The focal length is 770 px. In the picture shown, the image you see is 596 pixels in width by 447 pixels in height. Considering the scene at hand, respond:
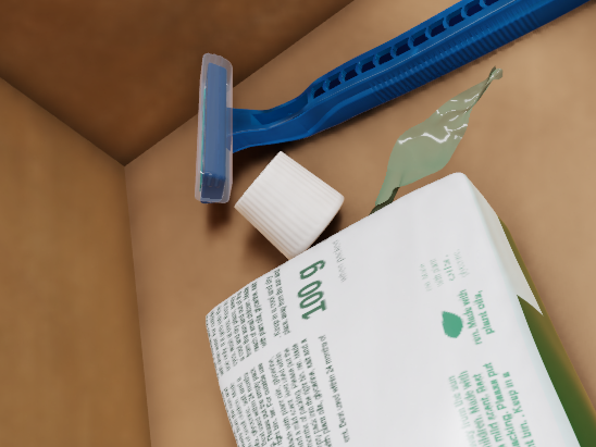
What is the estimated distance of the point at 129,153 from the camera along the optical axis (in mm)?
225

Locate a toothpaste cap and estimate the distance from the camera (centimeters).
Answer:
(286,219), 15.6 centimeters

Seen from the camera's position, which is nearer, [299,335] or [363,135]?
[299,335]

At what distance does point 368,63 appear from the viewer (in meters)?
0.176

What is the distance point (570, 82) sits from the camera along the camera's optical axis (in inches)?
5.95

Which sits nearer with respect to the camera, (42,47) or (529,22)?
(529,22)

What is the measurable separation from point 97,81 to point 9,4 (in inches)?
1.17

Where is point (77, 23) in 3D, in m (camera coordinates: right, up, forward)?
(-0.055, 0.050, 0.191)

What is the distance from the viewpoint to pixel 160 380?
0.178 meters

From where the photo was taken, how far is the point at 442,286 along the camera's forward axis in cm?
11.4

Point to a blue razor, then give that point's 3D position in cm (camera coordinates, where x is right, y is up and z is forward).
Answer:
(497, 15), at (4.2, 4.4, 16.0)

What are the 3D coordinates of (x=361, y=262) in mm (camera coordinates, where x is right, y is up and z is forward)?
(10, -6, 125)

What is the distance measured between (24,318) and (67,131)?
0.232ft

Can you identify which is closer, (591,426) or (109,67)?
(591,426)

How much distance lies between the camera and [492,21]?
161mm

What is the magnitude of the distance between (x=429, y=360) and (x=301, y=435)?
0.023 m

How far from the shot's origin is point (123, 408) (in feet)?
0.554

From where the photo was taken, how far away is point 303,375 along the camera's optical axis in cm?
12.0

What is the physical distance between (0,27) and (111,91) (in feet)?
0.107
